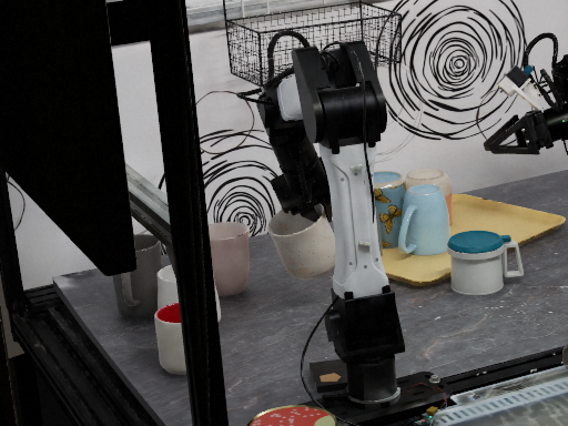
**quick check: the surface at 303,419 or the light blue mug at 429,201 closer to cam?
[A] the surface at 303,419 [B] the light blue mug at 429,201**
A

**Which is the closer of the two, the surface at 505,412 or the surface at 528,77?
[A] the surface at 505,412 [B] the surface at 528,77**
A

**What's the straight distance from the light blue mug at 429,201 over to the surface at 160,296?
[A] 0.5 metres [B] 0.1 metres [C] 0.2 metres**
A

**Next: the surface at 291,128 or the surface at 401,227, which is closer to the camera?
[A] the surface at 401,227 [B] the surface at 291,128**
B

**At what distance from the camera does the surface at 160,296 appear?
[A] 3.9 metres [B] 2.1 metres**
B

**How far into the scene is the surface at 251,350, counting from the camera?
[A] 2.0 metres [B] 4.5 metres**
A

